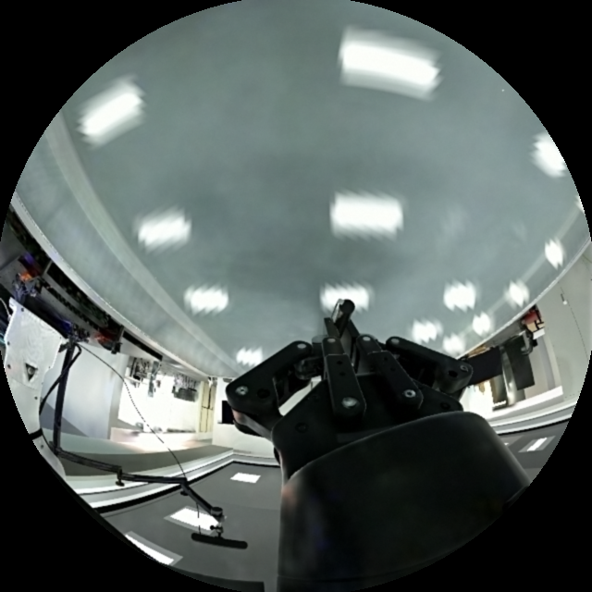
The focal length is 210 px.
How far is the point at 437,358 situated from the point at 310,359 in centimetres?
7.4

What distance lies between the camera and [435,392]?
7.3cm

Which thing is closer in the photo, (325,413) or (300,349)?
(325,413)

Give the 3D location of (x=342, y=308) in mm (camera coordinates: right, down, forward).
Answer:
(30, 8, 130)

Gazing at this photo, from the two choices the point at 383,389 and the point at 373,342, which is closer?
the point at 383,389

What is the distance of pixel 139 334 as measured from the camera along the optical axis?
25.2cm

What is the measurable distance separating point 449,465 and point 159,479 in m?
0.953

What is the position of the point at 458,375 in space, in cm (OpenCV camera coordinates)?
(8.2, 4.0, 7.7)

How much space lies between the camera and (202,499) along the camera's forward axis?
0.415 m

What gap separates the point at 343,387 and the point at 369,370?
3.0 centimetres

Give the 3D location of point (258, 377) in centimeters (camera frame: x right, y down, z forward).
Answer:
(-1.7, 3.8, 8.9)

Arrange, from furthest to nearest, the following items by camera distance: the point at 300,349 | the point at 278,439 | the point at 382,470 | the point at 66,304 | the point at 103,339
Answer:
the point at 103,339 → the point at 66,304 → the point at 300,349 → the point at 278,439 → the point at 382,470

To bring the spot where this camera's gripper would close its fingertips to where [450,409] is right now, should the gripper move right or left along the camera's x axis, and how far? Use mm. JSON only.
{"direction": "right", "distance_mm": 31}

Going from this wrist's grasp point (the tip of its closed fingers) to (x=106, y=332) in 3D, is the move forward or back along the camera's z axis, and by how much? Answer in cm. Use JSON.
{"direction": "forward", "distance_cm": 13.8}

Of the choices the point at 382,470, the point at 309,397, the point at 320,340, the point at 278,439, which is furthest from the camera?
the point at 320,340

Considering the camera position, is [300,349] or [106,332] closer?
[300,349]

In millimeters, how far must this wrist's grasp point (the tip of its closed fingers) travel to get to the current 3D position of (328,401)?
96

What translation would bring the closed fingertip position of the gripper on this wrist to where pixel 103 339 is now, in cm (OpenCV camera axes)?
(-43.5, 6.5, 12.3)

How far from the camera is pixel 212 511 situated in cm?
34.1

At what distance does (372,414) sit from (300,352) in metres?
0.053

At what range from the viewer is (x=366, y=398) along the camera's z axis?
77mm

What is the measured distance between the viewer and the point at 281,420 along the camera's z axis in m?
0.069

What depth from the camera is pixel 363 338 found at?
0.402ft

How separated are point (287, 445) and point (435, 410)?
0.060 m

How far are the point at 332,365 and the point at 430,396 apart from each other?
0.049 m

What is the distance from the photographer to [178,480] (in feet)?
1.608

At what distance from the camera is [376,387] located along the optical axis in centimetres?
8.3
